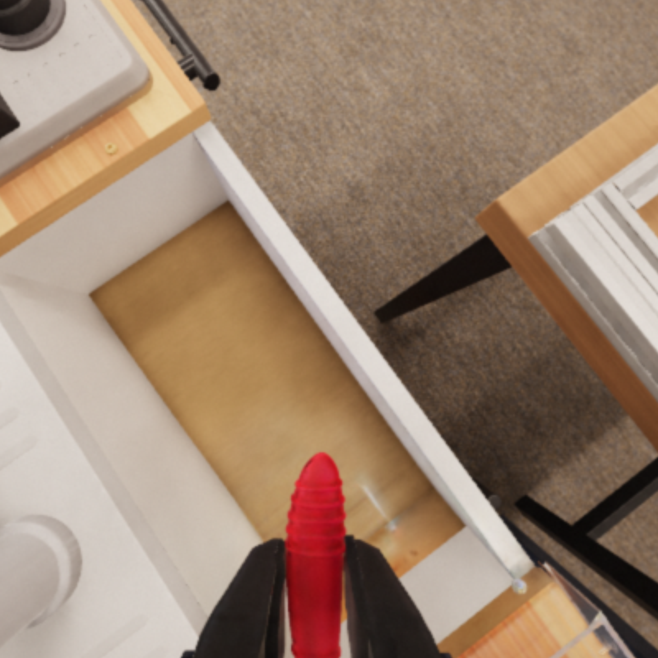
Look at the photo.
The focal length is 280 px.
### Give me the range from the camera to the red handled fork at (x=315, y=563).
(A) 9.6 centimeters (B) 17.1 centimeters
A

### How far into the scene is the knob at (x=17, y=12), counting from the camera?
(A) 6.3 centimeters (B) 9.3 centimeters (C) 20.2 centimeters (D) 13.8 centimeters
D

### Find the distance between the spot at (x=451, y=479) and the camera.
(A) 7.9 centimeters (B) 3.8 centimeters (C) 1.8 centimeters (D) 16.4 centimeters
D

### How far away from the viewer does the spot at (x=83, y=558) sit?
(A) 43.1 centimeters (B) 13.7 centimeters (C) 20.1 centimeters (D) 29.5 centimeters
B

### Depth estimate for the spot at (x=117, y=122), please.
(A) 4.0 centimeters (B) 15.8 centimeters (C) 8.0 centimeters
B

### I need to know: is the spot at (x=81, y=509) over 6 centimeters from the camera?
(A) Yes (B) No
A

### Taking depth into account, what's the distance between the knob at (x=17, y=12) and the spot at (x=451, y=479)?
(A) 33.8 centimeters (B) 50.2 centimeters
A

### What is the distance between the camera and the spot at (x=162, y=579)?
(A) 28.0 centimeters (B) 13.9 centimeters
B

